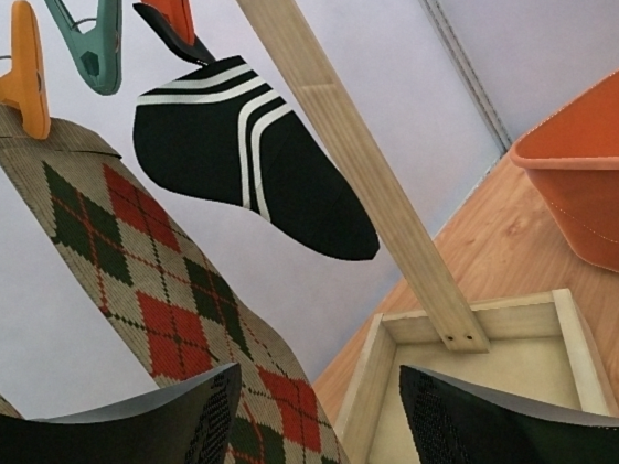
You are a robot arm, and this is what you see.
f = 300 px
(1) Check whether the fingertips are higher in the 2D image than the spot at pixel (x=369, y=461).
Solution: Yes
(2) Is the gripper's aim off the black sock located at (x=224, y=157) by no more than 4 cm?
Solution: No
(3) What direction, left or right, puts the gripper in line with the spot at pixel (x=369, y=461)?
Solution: Right
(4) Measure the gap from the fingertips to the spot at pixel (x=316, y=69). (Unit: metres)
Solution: Approximately 0.255 m
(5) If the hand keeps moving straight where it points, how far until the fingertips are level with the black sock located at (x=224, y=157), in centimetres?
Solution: Approximately 7.4 cm
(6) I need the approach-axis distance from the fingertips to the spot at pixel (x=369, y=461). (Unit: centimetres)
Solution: Approximately 12.7 cm
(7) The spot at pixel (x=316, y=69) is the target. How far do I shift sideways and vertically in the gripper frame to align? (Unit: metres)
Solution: 0.003 m to the right; 0.109 m up
